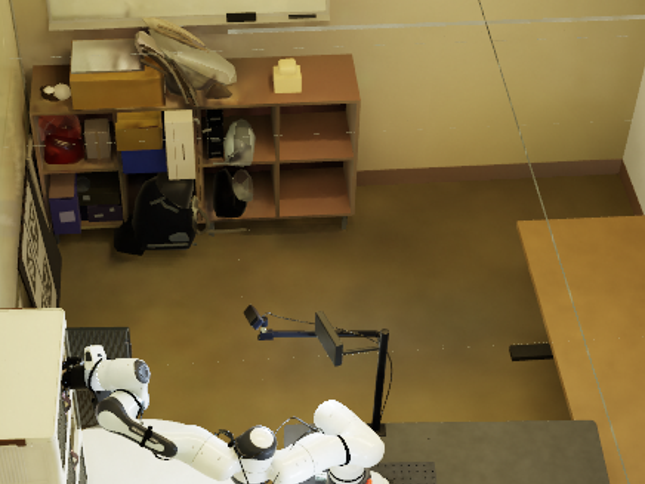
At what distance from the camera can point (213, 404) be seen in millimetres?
5753

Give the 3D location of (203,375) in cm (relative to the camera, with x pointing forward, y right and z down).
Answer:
(586.8, -51.1, 57.2)

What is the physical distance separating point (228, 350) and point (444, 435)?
1620 mm

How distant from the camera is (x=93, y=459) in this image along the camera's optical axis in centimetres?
463.3

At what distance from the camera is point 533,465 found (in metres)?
4.514

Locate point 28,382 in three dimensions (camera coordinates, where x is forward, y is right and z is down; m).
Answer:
(3.819, -0.819, 0.392)

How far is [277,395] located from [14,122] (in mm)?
1573

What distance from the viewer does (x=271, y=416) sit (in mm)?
5715

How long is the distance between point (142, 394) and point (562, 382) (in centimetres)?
172.7

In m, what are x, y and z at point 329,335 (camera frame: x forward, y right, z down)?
(4.165, 0.020, 0.284)

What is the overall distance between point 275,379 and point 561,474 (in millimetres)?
1698

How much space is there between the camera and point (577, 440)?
4.594 meters

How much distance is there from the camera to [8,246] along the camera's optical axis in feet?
17.199

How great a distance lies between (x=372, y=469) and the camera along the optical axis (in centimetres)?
446.6

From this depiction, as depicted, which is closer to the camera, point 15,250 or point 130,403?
point 130,403

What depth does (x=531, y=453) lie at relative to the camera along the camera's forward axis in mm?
4548

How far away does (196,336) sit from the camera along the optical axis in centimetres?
602.6

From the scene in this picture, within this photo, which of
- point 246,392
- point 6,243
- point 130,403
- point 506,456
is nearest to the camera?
point 130,403

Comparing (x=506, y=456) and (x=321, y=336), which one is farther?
(x=506, y=456)

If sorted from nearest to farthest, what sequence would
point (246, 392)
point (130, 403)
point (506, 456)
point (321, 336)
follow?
point (130, 403) → point (321, 336) → point (506, 456) → point (246, 392)

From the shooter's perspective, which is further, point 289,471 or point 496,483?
point 496,483

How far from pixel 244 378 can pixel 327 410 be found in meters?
1.785

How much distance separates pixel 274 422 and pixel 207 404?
29.6 centimetres
